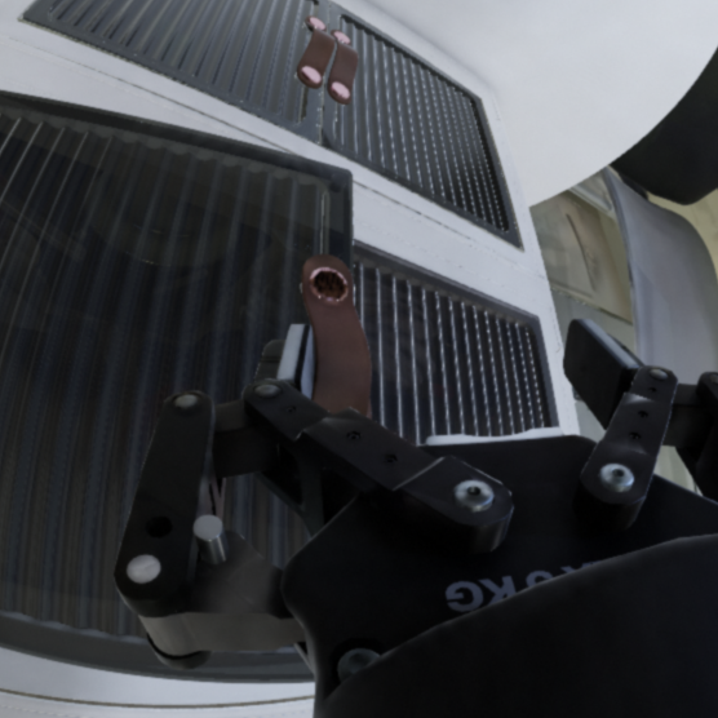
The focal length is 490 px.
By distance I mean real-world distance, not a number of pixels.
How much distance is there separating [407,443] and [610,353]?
7.7 cm

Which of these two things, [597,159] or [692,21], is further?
[597,159]

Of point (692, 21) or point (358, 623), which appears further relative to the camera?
point (692, 21)

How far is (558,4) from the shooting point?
0.379 metres

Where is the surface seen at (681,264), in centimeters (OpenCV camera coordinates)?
(70.5, -17.8, 88.8)

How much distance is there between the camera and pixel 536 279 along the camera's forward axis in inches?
14.77

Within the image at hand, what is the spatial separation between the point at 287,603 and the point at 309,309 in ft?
0.374

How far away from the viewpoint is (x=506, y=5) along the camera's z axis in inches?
15.23

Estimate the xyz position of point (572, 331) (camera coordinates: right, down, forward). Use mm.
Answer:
(72, -7, 153)

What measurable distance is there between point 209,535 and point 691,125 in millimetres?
1092

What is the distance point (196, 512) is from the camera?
0.079 m

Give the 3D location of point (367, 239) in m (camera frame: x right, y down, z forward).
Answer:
(0.005, -0.067, 0.268)

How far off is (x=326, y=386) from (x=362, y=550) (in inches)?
3.25

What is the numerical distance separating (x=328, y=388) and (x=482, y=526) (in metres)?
0.091

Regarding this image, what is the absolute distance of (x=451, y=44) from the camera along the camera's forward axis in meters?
0.437

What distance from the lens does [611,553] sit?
0.229ft

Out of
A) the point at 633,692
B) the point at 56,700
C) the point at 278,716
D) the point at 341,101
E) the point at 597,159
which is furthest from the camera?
the point at 597,159

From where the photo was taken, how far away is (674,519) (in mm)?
74

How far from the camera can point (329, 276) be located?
0.180m

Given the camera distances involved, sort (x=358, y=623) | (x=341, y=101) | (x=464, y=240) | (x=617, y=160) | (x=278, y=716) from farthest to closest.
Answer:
(x=617, y=160) → (x=464, y=240) → (x=341, y=101) → (x=278, y=716) → (x=358, y=623)

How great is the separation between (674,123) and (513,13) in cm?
60.1

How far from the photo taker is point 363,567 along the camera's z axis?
71mm
